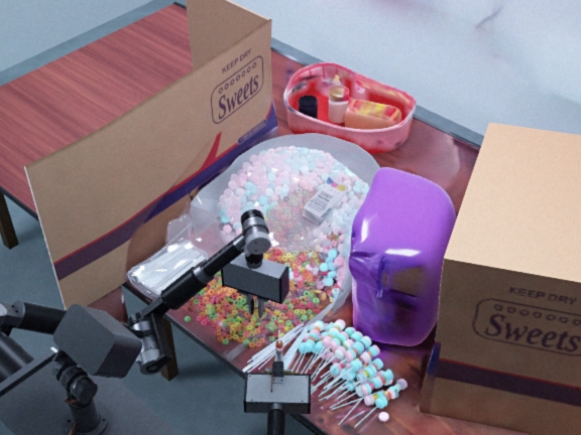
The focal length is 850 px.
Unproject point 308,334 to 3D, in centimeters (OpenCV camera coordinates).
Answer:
(4.6, 30.7, 222.0)

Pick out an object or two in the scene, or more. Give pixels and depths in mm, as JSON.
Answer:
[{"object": "small cylindrical container", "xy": [335, 116], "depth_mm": 2936}, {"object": "cardboard box", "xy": [555, 221], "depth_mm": 1799}]

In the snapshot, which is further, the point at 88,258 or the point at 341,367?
the point at 88,258

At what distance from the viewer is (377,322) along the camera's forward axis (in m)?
2.126

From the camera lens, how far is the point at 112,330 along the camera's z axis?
125.2 cm

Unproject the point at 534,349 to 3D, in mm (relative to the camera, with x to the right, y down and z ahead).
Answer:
(522, 284, 1824)

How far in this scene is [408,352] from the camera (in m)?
2.200

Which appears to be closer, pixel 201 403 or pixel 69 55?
pixel 201 403

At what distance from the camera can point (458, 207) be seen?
8.601 feet

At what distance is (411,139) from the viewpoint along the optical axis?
2887 mm

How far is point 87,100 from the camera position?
10.127ft

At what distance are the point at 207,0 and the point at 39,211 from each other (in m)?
0.933

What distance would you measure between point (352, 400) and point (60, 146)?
140.6 cm

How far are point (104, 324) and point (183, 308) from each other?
106.8 cm

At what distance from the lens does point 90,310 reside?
128.9cm

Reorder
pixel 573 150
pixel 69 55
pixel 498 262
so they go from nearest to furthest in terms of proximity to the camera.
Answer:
pixel 498 262 → pixel 573 150 → pixel 69 55

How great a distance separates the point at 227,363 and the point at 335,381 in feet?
1.026

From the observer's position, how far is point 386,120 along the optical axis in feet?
9.186
